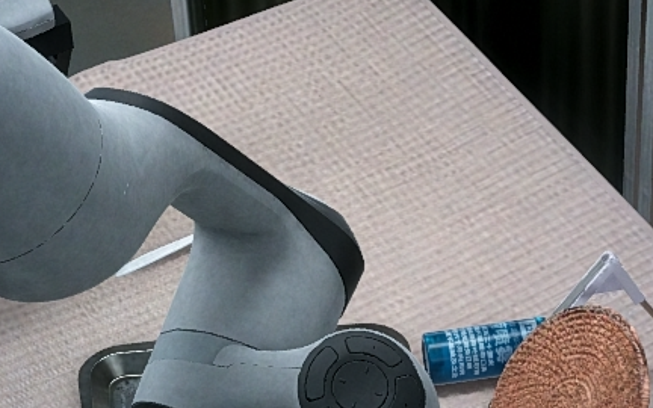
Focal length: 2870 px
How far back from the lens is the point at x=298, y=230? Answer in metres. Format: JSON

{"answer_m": 1.65}

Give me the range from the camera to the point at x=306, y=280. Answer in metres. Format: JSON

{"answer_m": 1.66}

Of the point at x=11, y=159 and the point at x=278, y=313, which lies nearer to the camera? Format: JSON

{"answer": "point at x=11, y=159"}

